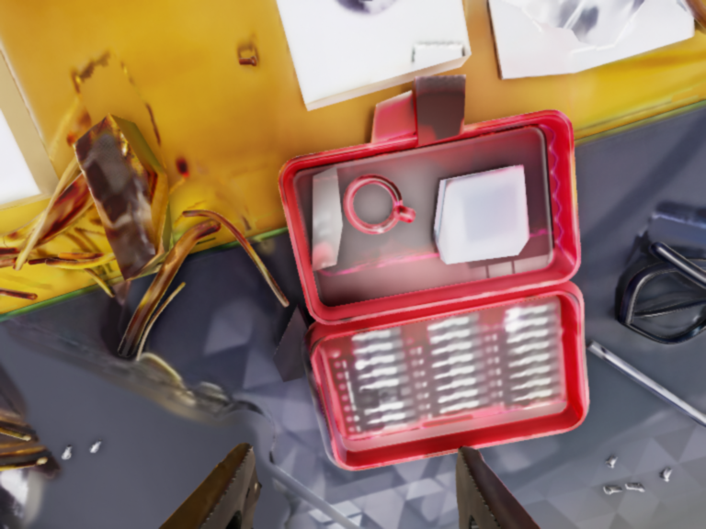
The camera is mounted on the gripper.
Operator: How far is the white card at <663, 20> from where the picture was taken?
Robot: 18.0 cm
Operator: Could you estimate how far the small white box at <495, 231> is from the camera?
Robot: 18.3 cm
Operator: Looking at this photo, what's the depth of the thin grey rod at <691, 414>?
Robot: 22.4 cm
